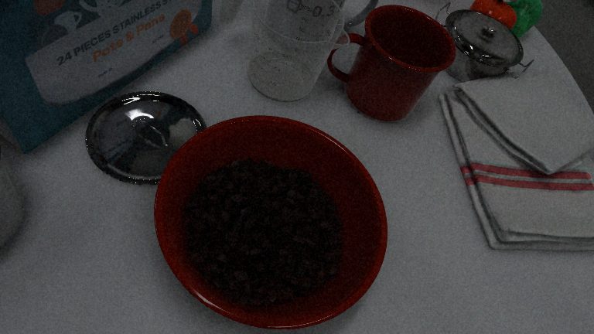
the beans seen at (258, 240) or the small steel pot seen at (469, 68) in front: beans
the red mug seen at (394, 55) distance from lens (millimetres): 467
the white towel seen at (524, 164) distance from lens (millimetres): 445
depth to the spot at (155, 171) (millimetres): 353
